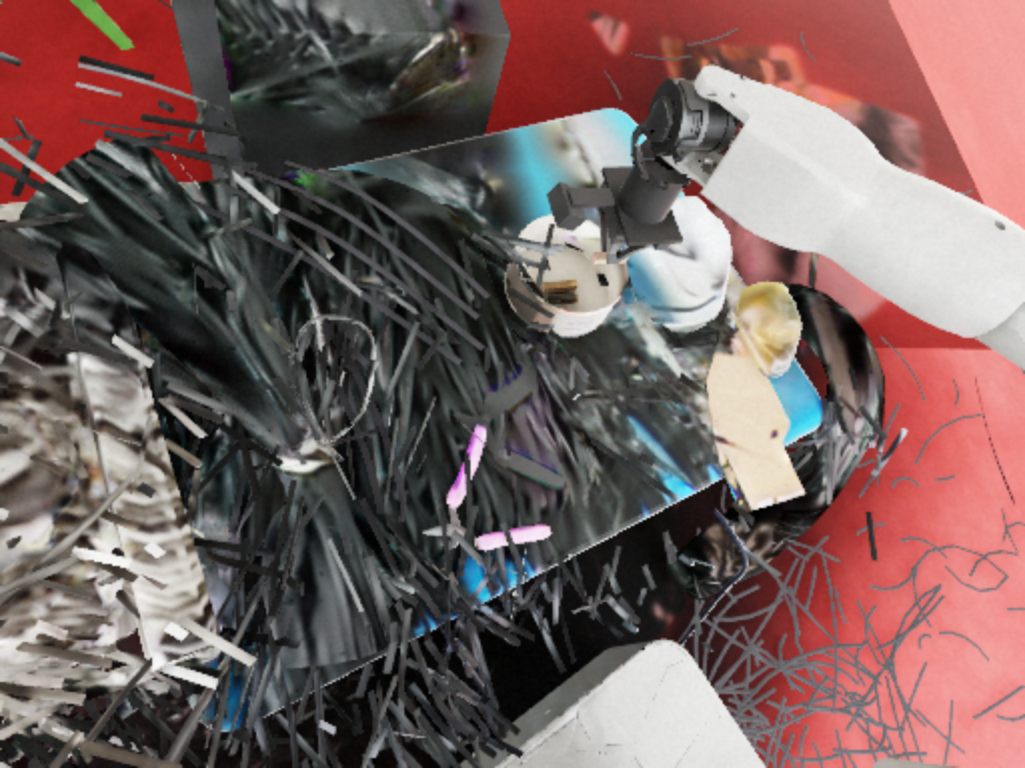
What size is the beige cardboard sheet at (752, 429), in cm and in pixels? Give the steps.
True span ≈ 28.6 cm
Endpoints: (728, 308), (768, 505)
Span in the image = √((768 - 728)² + (505 - 308)²) = 201 px
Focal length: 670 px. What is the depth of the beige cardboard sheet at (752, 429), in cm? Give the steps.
Depth = focal length · true span / span in the image = 670 · 28.6 / 201 = 95.3 cm
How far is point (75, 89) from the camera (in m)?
1.449
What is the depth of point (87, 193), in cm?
65.0
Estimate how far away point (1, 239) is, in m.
0.612
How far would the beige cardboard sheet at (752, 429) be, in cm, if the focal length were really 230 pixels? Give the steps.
Depth = focal length · true span / span in the image = 230 · 28.6 / 201 = 32.7 cm
